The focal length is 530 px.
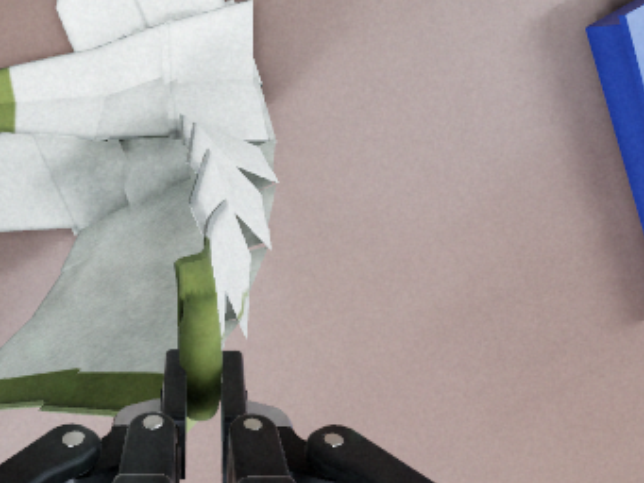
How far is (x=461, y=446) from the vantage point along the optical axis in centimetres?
69.9

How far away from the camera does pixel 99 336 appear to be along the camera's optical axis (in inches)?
11.30

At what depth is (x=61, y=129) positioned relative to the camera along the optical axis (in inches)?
17.57

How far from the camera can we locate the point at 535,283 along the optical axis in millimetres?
643

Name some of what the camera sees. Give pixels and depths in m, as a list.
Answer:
- hooded sweatshirt [153, 149]: 0.482 m

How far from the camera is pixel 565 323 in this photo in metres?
0.670

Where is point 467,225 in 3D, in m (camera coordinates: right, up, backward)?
(0.135, 0.014, -0.602)

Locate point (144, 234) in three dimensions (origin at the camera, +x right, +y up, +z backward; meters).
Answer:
(-0.154, 0.005, -0.425)

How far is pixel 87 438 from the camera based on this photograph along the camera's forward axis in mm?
110

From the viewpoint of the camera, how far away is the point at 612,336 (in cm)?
69.0

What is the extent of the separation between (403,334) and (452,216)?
0.141 metres

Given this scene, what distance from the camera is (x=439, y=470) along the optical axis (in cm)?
70.5
